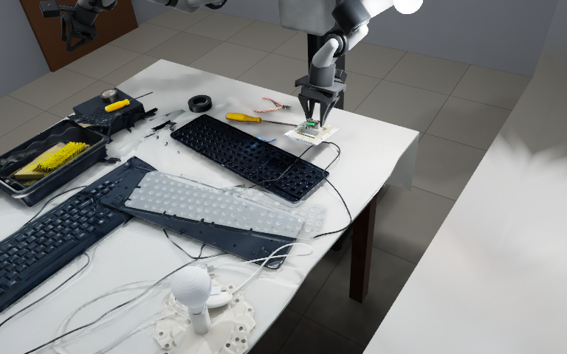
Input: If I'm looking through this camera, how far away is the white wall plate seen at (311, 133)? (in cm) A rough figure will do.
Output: 108 cm
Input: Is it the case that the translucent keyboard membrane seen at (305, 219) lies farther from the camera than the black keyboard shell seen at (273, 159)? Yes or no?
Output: no
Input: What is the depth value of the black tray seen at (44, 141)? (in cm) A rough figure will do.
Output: 117 cm
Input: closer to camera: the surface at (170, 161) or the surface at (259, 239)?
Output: the surface at (259, 239)
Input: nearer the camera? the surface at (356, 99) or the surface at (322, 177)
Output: the surface at (322, 177)
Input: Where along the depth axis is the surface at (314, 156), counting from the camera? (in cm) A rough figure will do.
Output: 112 cm
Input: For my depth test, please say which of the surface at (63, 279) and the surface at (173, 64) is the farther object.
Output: the surface at (173, 64)
